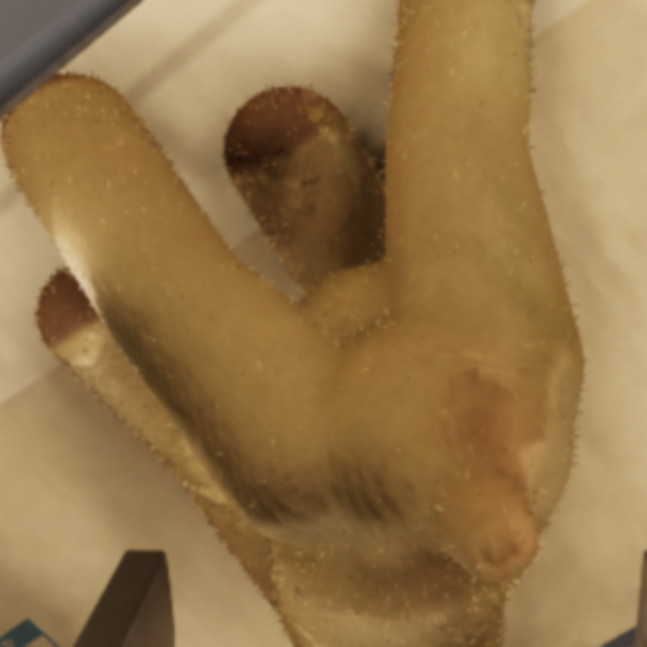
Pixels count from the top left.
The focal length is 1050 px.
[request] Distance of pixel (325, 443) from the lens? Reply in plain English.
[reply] That's 15.9 centimetres.
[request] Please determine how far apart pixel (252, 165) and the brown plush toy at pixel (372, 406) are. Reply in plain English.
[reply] I get 6.9 centimetres.
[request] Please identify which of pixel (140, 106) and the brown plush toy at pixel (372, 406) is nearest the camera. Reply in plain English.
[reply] The brown plush toy at pixel (372, 406) is nearer the lens.
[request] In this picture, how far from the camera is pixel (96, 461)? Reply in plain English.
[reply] Depth: 25.8 centimetres.
